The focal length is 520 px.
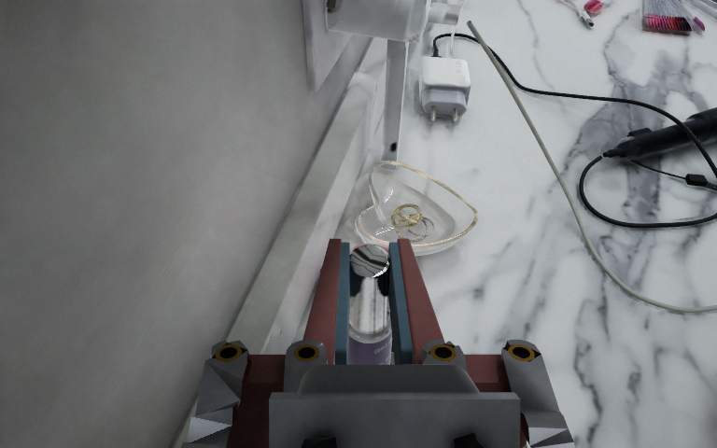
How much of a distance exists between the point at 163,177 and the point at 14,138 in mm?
65

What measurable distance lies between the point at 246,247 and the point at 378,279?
0.12 metres

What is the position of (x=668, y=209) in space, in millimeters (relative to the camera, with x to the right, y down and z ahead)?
(242, -11, 408)

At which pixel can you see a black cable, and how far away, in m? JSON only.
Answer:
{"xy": [708, 157], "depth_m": 0.424}

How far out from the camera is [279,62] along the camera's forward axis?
267 millimetres

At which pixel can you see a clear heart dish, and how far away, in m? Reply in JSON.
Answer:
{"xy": [445, 201], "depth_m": 0.389}

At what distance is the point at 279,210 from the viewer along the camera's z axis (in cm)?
31.4

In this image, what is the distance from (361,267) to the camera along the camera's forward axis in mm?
177

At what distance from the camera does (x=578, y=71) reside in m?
0.54

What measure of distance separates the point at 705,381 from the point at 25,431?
345mm

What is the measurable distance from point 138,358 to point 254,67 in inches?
5.28

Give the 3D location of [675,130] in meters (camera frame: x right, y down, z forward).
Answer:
(0.268, -0.079, 0.441)

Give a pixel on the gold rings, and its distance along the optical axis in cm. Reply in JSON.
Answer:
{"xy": [410, 218], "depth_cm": 37.4}

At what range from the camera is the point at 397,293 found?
15.6 cm

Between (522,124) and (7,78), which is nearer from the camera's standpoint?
(7,78)

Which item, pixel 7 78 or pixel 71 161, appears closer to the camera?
pixel 7 78

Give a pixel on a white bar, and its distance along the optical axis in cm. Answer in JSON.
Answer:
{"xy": [390, 142], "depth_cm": 41.3}

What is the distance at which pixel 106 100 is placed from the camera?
0.482 ft

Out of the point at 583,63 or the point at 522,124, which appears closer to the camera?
the point at 522,124

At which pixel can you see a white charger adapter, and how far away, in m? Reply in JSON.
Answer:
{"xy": [452, 88], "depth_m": 0.477}

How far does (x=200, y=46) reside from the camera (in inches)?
7.46

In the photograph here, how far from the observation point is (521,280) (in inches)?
14.21
